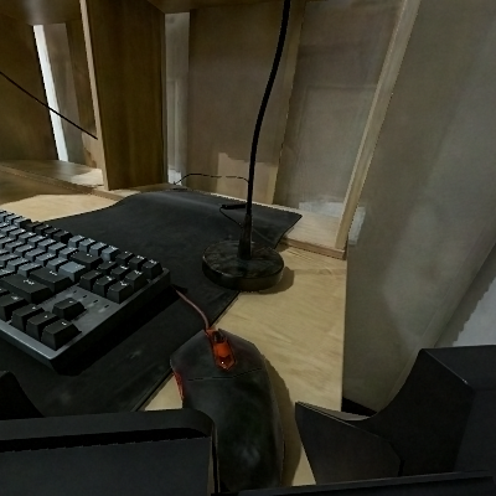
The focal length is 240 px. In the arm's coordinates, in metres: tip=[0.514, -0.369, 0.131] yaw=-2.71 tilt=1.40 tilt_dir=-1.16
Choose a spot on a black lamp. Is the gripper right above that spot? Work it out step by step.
Black lamp: at (238, 257)
Where the gripper would land: (227, 443)
Error right in the image ≈ 0.015 m
Error up in the image ≈ 0.217 m
Image right, in the arm's axes = (cos(yaw), sin(yaw)) = (cos(-2.71), sin(-2.71)) = (-0.908, -0.418)
Image up, in the arm's axes = (-sin(yaw), cos(yaw)) = (0.418, -0.908)
Move = error right × image right + error up × image up = 0.015 × (-0.908, -0.418) + 0.217 × (0.418, -0.908) = (0.077, -0.203) m
Target = tip + move = (0.514, -0.369) + (0.077, -0.203) = (0.591, -0.572) m
Length of the move = √(0.077² + (-0.203)²) = 0.217 m
Lined up (within 0.02 m)? 0.217 ≥ 0.02, so no
